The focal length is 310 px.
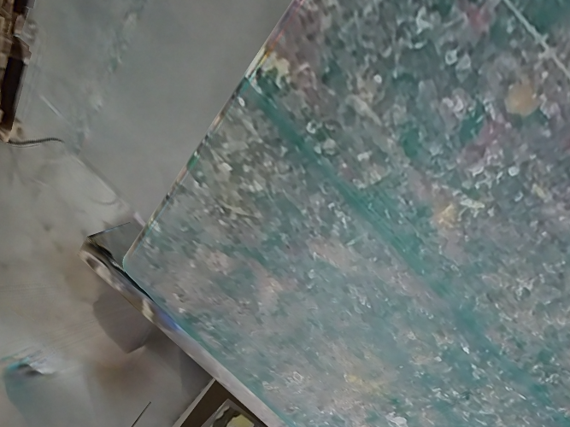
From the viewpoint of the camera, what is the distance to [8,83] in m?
1.430

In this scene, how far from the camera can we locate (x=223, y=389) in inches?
49.74

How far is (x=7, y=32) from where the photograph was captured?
4.573 feet

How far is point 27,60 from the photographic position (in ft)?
4.555

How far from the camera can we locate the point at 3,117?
4.868 feet
